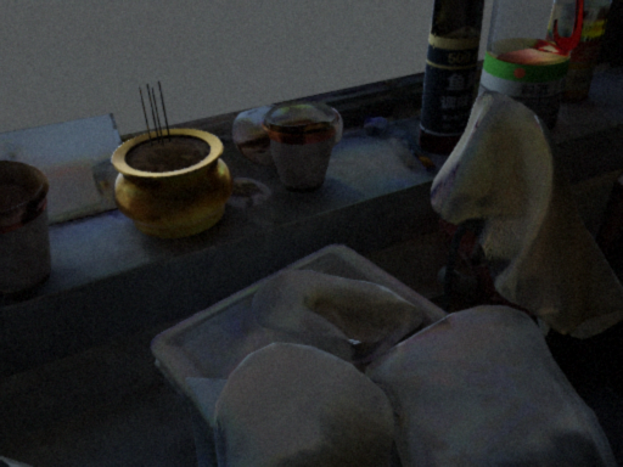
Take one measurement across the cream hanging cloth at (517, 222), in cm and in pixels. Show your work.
Real size ≈ 18.5 cm
Edges: (467, 122), (574, 336)
Apparent size = sqrt((574 - 467)^2 + (336 - 122)^2) = 239 px
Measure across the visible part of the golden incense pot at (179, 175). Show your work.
Real size ≈ 11.9 cm
Edges: (131, 138), (217, 222)
Apparent size = sqrt((217 - 131)^2 + (222 - 138)^2) = 120 px
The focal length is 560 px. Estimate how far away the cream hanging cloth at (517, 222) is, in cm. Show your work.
Distance from the camera = focal length * real size / apparent size = 560 * 18.5 / 239 = 43.3 cm
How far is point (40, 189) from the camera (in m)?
0.44
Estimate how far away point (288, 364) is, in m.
0.35
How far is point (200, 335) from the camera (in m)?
0.46
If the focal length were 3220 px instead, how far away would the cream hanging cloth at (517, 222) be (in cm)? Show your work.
Distance from the camera = focal length * real size / apparent size = 3220 * 18.5 / 239 = 249.2 cm
